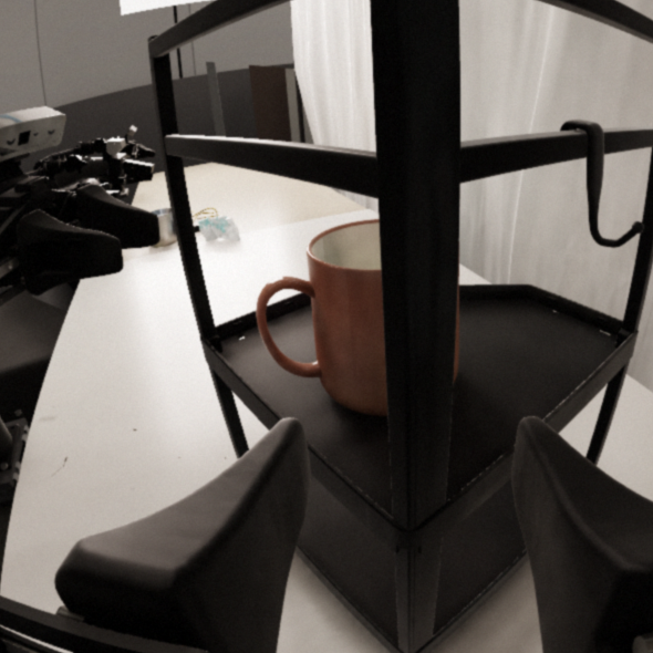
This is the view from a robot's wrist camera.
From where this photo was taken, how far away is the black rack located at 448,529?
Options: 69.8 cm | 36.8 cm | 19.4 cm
19.4 cm
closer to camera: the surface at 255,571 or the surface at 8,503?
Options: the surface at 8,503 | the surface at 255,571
the surface at 255,571
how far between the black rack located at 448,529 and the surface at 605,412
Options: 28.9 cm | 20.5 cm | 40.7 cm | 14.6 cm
20.5 cm
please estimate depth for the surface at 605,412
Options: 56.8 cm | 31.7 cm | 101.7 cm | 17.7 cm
31.7 cm
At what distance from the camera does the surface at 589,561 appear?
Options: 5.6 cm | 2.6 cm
5.6 cm
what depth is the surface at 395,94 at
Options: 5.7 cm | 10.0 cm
10.0 cm
